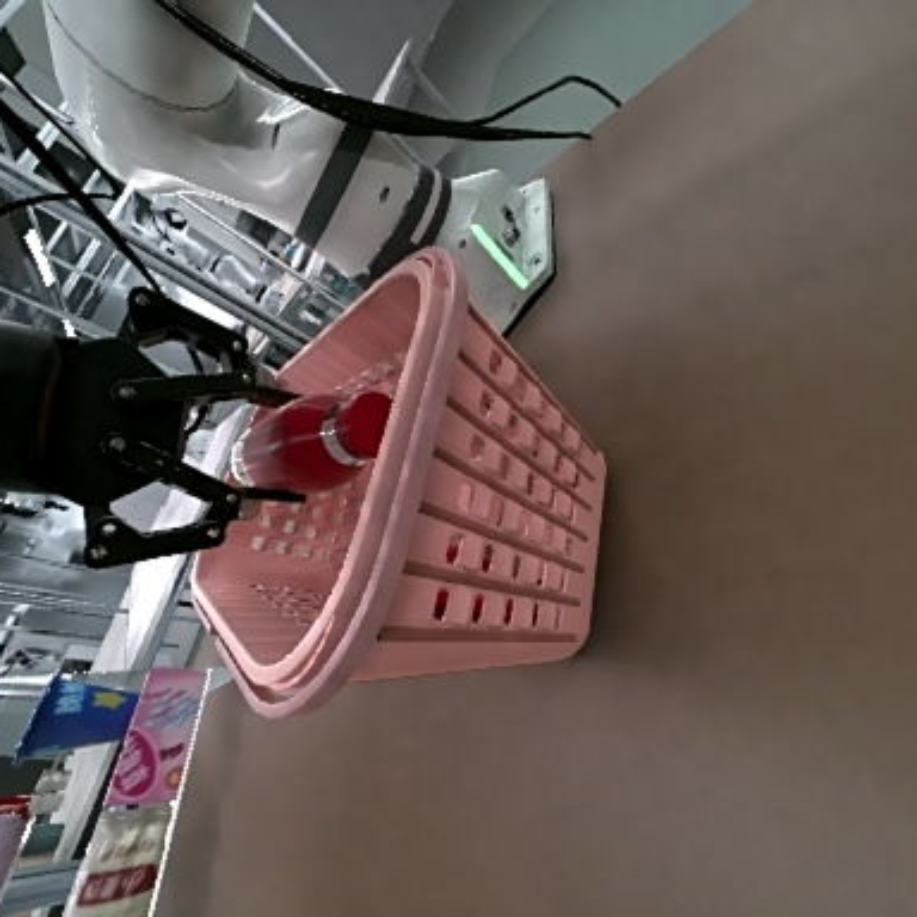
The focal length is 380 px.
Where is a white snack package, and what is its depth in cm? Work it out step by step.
Position in the image: (103, 891)
Edges: (86, 852), (159, 871)
Apparent span = sqrt((159 - 86)^2 + (871 - 852)^2) = 75 px
Physical span ≈ 8.1 cm
Depth = focal length * physical span / apparent span = 380 * 8.1 / 75 = 41.0 cm
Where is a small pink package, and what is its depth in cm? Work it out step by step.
Position in the image: (161, 731)
Edges: (129, 730), (188, 750)
Apparent span = sqrt((188 - 129)^2 + (750 - 730)^2) = 62 px
Physical span ≈ 7.6 cm
Depth = focal length * physical span / apparent span = 380 * 7.6 / 62 = 46.6 cm
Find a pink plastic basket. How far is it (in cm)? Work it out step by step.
Position in the image: (531, 466)
Edges: (222, 655), (558, 404)
Apparent span = sqrt((558 - 222)^2 + (655 - 404)^2) = 419 px
Physical span ≈ 19.8 cm
Depth = focal length * physical span / apparent span = 380 * 19.8 / 419 = 18.0 cm
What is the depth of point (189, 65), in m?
0.236
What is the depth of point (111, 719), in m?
0.490
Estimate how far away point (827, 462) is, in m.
0.168
